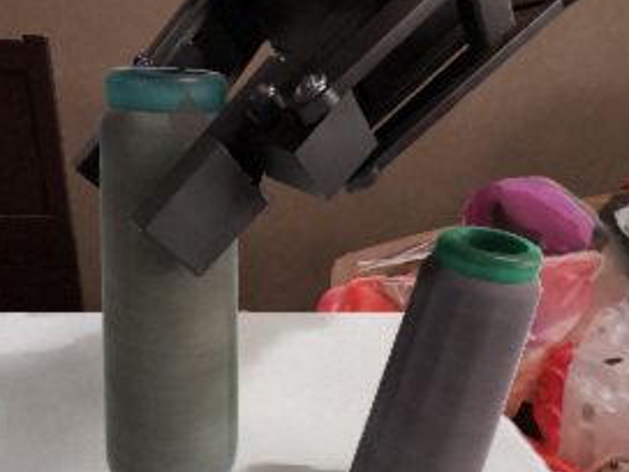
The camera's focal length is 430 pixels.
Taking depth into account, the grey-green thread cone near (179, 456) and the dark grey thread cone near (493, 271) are 8.4 cm apart.
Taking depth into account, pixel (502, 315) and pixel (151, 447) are 8.7 cm apart.
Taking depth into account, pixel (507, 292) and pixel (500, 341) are 1.2 cm apart.
